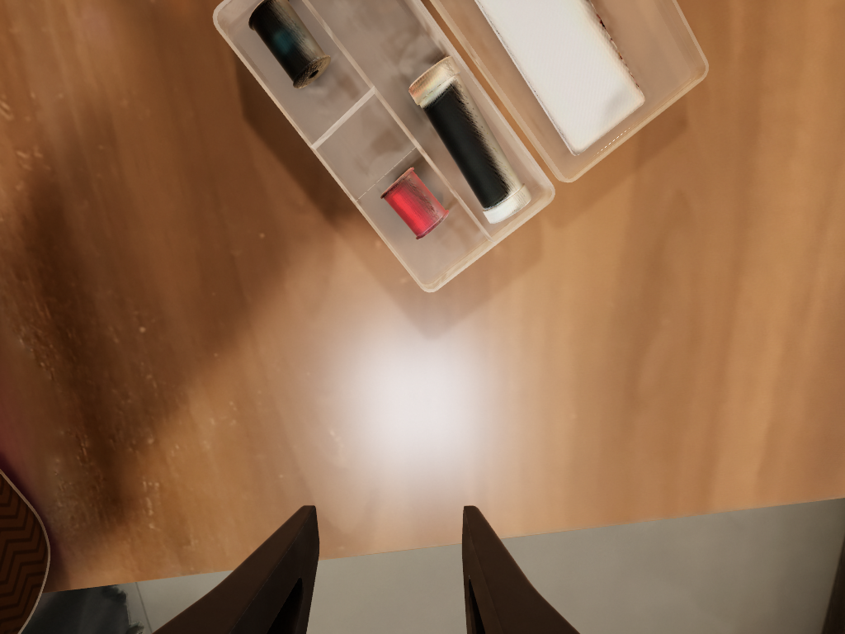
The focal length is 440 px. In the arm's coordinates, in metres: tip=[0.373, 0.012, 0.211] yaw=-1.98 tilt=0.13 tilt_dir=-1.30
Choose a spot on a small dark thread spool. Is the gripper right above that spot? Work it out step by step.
Small dark thread spool: at (295, 47)
Spot straight below the gripper: (383, 358)
Offset right in the picture ≈ -0.029 m
Offset up in the picture ≈ 0.126 m
Picture right, in the arm's axes = (cos(yaw), sin(yaw)) = (cos(-1.98), sin(-1.98)) = (-0.398, -0.917)
Picture up, in the arm's axes = (-sin(yaw), cos(yaw)) = (0.917, -0.398)
Move = offset right × picture right + offset up × picture up = -0.029 × (-0.398, -0.917) + 0.126 × (0.917, -0.398) = (0.127, -0.024) m
New position = tip + move = (0.373, 0.012) + (0.127, -0.024) = (0.500, -0.012) m
Length of the move = √(0.127² + (-0.024)²) = 0.129 m
Lined up (within 0.02 m)? 0.129 ≥ 0.02, so no
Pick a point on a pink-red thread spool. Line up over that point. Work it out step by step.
Pink-red thread spool: at (404, 198)
Spot straight below the gripper: (383, 358)
Offset right in the picture ≈ 0.009 m
Offset up in the picture ≈ 0.074 m
Picture right, in the arm's axes = (cos(yaw), sin(yaw)) = (cos(-1.98), sin(-1.98)) = (-0.398, -0.917)
Picture up, in the arm's axes = (-sin(yaw), cos(yaw)) = (0.917, -0.398)
Move = offset right × picture right + offset up × picture up = 0.009 × (-0.398, -0.917) + 0.074 × (0.917, -0.398) = (0.064, -0.038) m
New position = tip + move = (0.373, 0.012) + (0.064, -0.038) = (0.437, -0.026) m
Length of the move = √(0.064² + (-0.038)²) = 0.074 m
Lined up before moving (within 0.02 m)? 0.074 ≥ 0.02, so no
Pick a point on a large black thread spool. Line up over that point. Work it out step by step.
Large black thread spool: at (432, 86)
Spot straight below the gripper: (383, 358)
Offset right in the picture ≈ 0.021 m
Offset up in the picture ≈ 0.114 m
Picture right, in the arm's axes = (cos(yaw), sin(yaw)) = (cos(-1.98), sin(-1.98)) = (-0.398, -0.917)
Picture up, in the arm's axes = (-sin(yaw), cos(yaw)) = (0.917, -0.398)
Move = offset right × picture right + offset up × picture up = 0.021 × (-0.398, -0.917) + 0.114 × (0.917, -0.398) = (0.096, -0.065) m
New position = tip + move = (0.373, 0.012) + (0.096, -0.065) = (0.469, -0.053) m
Length of the move = √(0.096² + (-0.065)²) = 0.116 m
Lined up before moving (within 0.02 m)? 0.116 ≥ 0.02, so no
